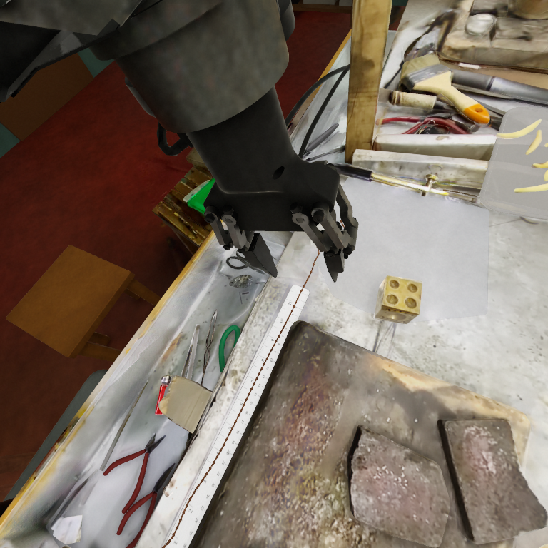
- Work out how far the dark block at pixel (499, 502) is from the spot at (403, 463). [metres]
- 0.067 meters
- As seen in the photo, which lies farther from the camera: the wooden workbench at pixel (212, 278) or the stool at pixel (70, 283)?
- the stool
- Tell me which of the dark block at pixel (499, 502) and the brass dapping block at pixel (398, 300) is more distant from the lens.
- the brass dapping block
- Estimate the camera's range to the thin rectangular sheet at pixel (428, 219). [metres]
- 0.357 meters
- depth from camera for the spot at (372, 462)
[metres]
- 0.217 meters
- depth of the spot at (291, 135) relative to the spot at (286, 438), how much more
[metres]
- 0.440 meters
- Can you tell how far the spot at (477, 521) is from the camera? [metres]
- 0.193 meters
